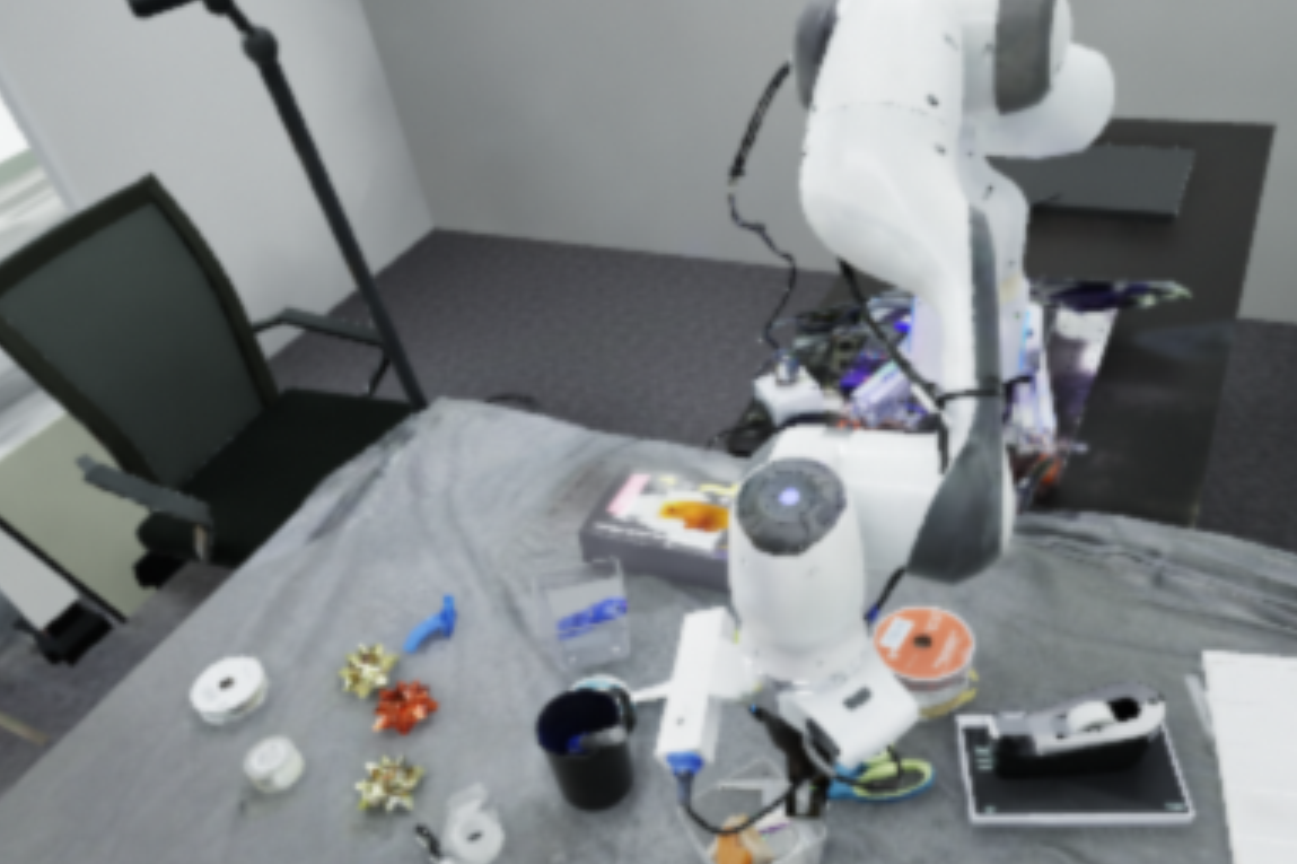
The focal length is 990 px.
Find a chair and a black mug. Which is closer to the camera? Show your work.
Chair: pixel (198, 425), depth ≈ 198.2 cm
Black mug: pixel (594, 780), depth ≈ 92.9 cm
Comparison: 92.9 < 198.2
Answer: black mug
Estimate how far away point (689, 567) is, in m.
1.163
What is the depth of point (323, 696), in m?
1.141
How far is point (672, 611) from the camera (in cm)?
116.1
